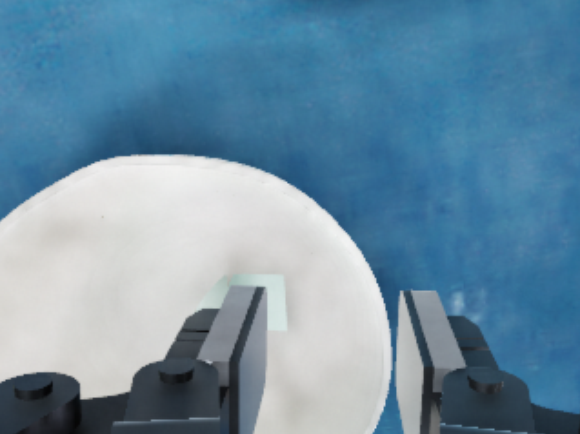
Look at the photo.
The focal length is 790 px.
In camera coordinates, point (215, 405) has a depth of 10.6 centimeters.
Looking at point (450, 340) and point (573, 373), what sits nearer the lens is point (450, 340).
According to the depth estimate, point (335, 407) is 23.7 centimeters from the camera.
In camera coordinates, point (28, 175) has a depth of 25.8 centimeters.
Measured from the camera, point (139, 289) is 25.5 centimeters away.
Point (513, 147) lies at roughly 24.9 centimeters from the camera.
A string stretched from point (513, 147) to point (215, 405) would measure 17.1 centimeters.
